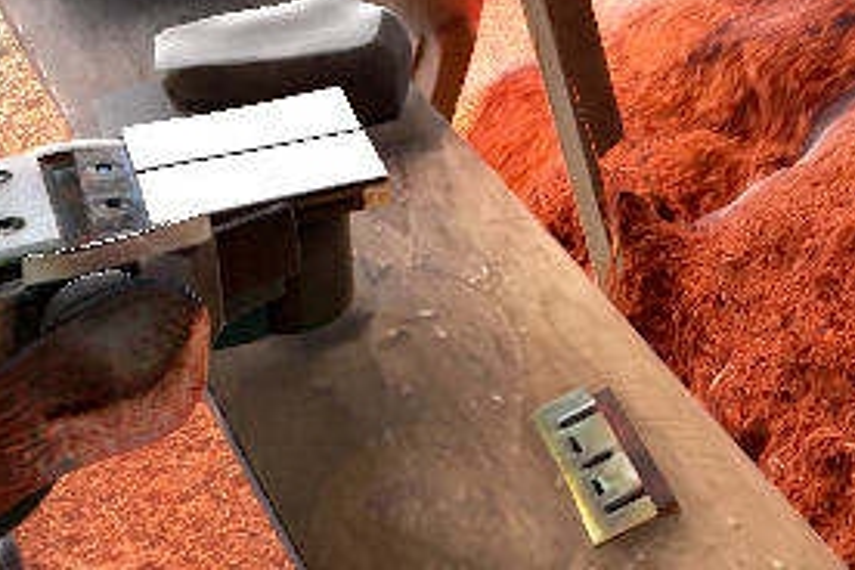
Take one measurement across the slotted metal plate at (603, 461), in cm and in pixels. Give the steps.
Real span ≈ 3.1 cm
Opposite edges: (567, 479), (642, 443)
Span in pixels = √((642 − 567)² + (479 − 443)²) = 83 px
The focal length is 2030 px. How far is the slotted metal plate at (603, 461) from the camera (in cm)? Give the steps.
Depth = focal length × real span ÷ span in pixels = 2030 × 3.1 ÷ 83 = 75.8 cm
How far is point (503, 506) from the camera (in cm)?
73.0
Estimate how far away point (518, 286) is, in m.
0.85
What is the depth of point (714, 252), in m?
1.77
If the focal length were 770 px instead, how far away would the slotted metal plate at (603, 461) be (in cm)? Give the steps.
Depth = focal length × real span ÷ span in pixels = 770 × 3.1 ÷ 83 = 28.8 cm
